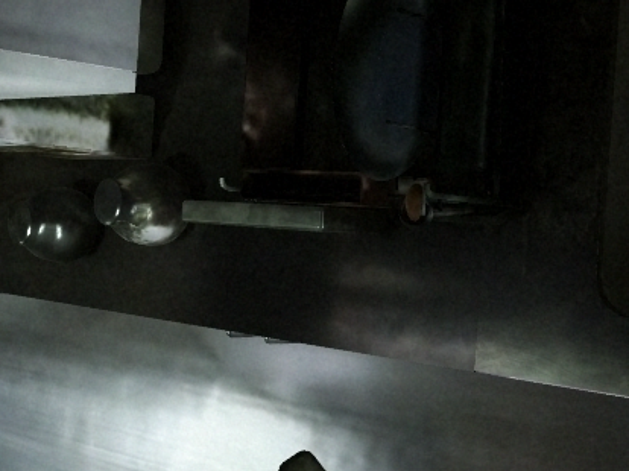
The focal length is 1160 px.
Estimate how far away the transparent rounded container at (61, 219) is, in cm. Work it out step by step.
Physical size ≈ 14.2 cm
Edges: (7, 224), (96, 224)
Apparent size = 96 - 7 = 89 px
Distance = focal length × physical size / apparent size = 1160 × 14.2 / 89 = 185.1 cm
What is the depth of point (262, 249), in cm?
163.1
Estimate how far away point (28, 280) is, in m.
2.055
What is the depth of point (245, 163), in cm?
146.6
